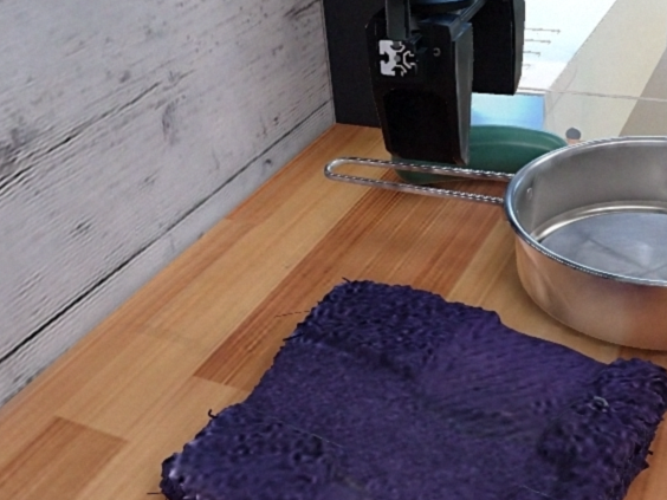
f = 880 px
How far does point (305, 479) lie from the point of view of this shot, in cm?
22.0
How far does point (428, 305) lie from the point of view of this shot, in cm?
27.5
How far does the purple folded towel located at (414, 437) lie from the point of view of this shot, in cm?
23.1
